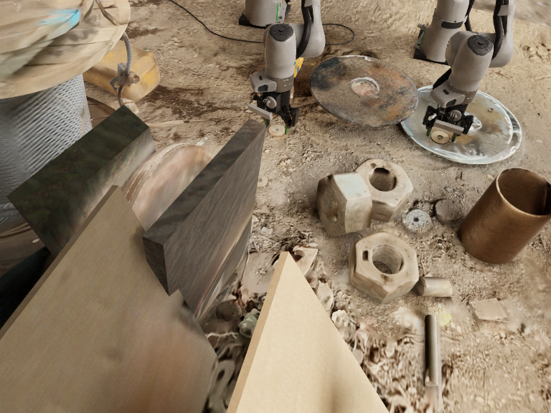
The pin seen at 432,354 lies at a distance from the spot at 299,252 of about 0.392 m.
Measured from the camera, the hexagonal metal block seen at 341,206 is 1.185 m away.
Between the spot at 495,130 and the spot at 77,101, the lens is nearest to the spot at 77,101.
The distance between the lens and the rusty steel pipe seen at 516,192 is 1.261 m.
The z-distance from the camera to the pin seen at 432,354 is 1.081 m.
For the spot at 502,310 versus the rusty metal disc seen at 330,73, the deeper object is the rusty metal disc seen at 330,73.
